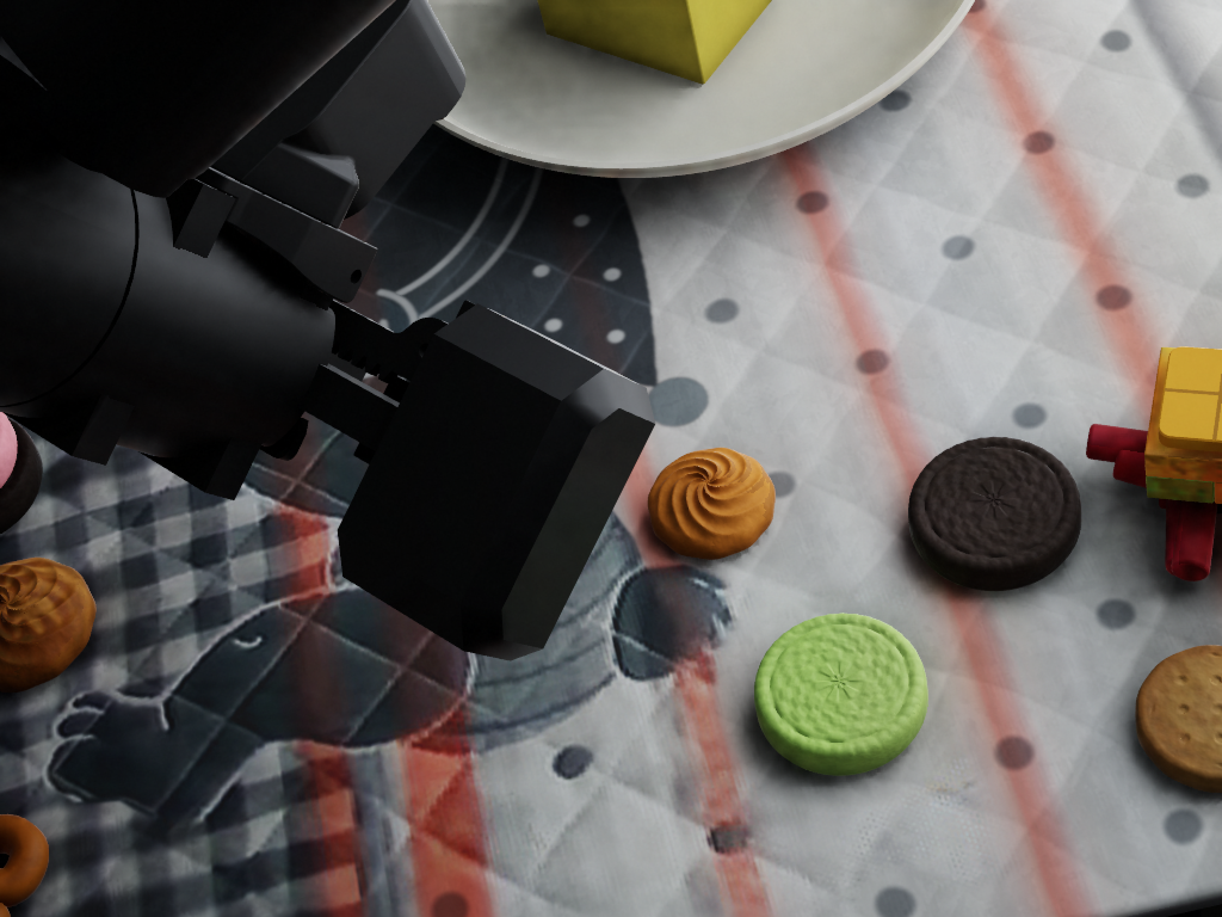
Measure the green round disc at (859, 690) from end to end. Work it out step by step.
Actual size ~ 4.1 cm
Opposite edges: (756, 711), (925, 677)
Size in pixels = sqrt((925 - 756)**2 + (711 - 677)**2) = 172 px
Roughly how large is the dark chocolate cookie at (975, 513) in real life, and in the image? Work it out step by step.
Actual size ~ 4.2 cm
Opposite edges: (908, 513), (1080, 513)
Size in pixels = 1080 - 908 = 172 px
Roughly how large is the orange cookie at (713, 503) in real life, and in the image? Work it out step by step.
Actual size ~ 3.3 cm
Opposite edges: (650, 519), (774, 488)
Size in pixels = sqrt((774 - 650)**2 + (519 - 488)**2) = 128 px
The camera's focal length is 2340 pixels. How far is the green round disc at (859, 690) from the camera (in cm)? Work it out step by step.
Depth = focal length * actual size / size in pixels = 2340 * 4.1 / 172 = 55.8 cm
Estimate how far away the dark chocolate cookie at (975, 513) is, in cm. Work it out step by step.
Depth = focal length * actual size / size in pixels = 2340 * 4.2 / 172 = 57.1 cm
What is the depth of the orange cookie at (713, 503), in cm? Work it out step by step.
Depth = focal length * actual size / size in pixels = 2340 * 3.3 / 128 = 60.3 cm
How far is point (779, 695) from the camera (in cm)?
56.0
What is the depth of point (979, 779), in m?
0.55
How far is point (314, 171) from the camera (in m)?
0.46
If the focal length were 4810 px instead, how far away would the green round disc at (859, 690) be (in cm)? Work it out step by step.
Depth = focal length * actual size / size in pixels = 4810 * 4.1 / 172 = 114.7 cm
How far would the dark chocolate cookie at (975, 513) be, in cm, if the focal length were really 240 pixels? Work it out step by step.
Depth = focal length * actual size / size in pixels = 240 * 4.2 / 172 = 5.9 cm
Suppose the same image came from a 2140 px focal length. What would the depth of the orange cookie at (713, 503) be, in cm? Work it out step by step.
Depth = focal length * actual size / size in pixels = 2140 * 3.3 / 128 = 55.2 cm
